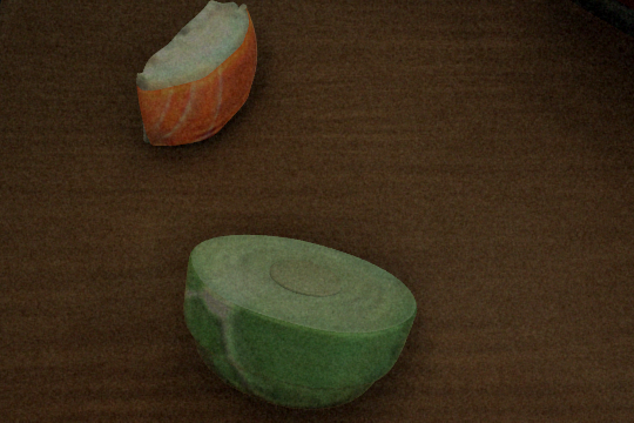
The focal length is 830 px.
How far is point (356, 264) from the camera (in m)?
0.23
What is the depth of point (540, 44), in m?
0.34
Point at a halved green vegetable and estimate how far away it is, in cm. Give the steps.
Pixel: (319, 350)
Opposite edges: (184, 292), (400, 354)
Size in the image = √((400 - 184)² + (354 - 292)²) = 225 px
Real size ≈ 5.5 cm
Depth = focal length · real size / size in the image = 830 · 5.5 / 225 = 20.3 cm
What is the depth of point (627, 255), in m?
0.27
